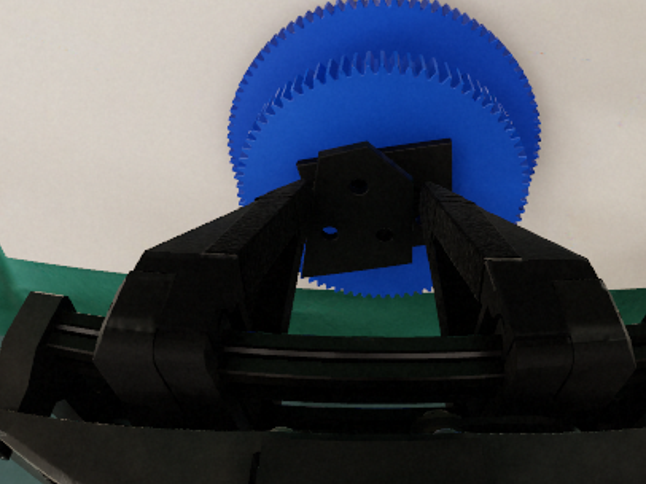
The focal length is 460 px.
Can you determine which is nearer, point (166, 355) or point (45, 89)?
point (166, 355)

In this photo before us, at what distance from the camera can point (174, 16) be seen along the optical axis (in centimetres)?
18.6

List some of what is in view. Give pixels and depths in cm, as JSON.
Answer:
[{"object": "bracket plate", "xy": [325, 255], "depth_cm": 17.0}]

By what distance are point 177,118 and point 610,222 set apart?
0.25m

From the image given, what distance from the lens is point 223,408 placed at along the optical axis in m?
0.09

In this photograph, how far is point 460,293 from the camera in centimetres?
13.2

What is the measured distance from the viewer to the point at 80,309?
37.5 cm

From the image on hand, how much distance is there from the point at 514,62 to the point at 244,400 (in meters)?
0.17

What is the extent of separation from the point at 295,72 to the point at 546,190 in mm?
148

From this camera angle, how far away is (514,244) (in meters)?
0.10

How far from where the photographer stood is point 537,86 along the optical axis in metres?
0.19

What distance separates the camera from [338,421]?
4.25 inches

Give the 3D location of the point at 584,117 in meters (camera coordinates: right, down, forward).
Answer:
(0.130, -0.060, 0.199)

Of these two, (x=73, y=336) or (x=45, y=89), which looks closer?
(x=73, y=336)

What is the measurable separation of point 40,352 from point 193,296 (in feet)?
0.12

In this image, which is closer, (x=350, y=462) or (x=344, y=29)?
(x=350, y=462)

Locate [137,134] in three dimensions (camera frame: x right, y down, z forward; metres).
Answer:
(-0.100, -0.055, 0.230)

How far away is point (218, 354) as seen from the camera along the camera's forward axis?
0.282 ft
